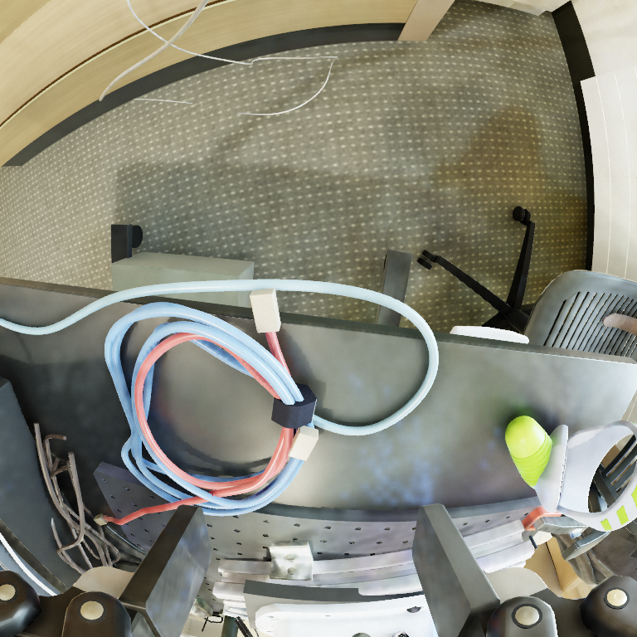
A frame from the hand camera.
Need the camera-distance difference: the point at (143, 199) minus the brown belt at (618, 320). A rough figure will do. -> 15 inches
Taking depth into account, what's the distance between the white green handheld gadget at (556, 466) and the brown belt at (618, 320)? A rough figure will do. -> 22 inches
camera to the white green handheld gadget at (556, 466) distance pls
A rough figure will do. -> 6 inches
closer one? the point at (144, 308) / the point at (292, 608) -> the point at (144, 308)
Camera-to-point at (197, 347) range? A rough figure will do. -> 7 inches
